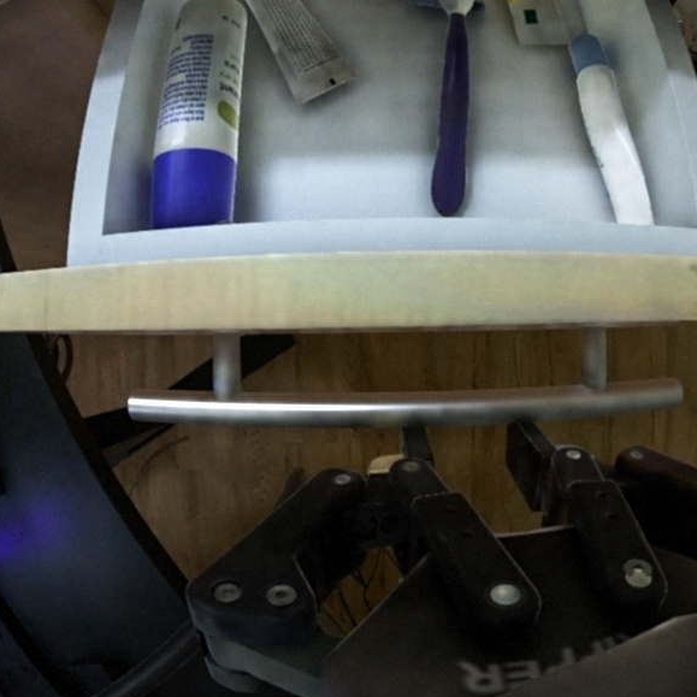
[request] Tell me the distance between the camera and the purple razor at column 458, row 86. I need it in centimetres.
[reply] 16.2 cm
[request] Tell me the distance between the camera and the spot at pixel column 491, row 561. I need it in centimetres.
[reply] 7.0 cm
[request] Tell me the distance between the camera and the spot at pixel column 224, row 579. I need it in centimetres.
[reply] 7.4 cm
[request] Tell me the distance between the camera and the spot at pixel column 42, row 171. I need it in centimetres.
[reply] 33.4 cm
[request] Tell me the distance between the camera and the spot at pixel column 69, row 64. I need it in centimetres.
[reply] 18.7 cm
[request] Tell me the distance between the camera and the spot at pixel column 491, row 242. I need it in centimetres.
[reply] 13.0 cm
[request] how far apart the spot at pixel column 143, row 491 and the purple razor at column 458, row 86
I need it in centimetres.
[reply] 103.1 cm
